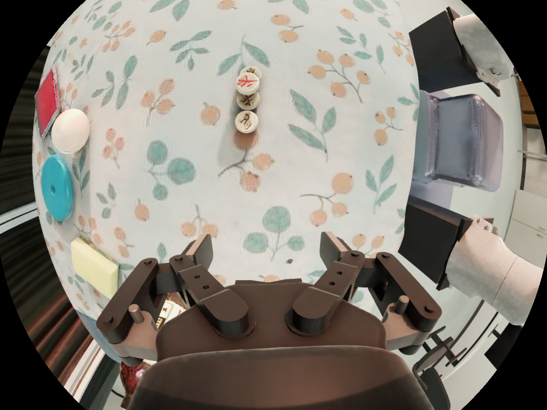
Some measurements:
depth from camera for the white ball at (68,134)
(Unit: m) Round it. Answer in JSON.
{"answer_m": 0.12}
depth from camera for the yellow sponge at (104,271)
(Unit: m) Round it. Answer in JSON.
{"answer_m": 0.20}
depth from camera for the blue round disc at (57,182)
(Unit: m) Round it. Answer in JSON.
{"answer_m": 0.17}
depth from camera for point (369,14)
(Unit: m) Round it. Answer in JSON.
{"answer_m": 0.15}
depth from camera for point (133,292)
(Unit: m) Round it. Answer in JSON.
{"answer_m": 0.06}
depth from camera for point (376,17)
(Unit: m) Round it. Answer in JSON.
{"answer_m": 0.15}
